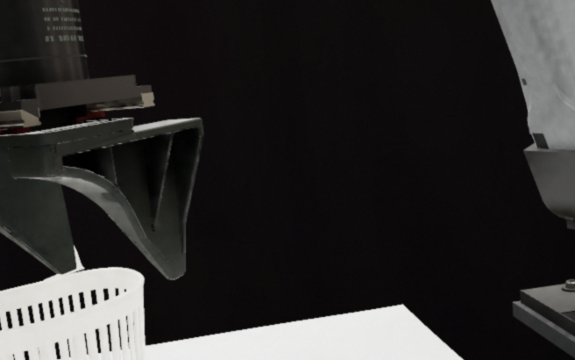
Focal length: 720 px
### Give me the range from the camera to the spot at column 371, row 60. Tell me briefly.
It's roughly 1.35 m from the lens.

### How much further away from here is the spot at column 386, row 50 than the spot at column 24, row 47? Tell me briefly.
Approximately 1.05 m.

### In this picture, how far from the camera is the spot at column 140, row 94? Tell me briefly.
Its depth is about 0.34 m.

### Is the spot at column 254, row 6 less than 3 m out from the lens? True or false?
true

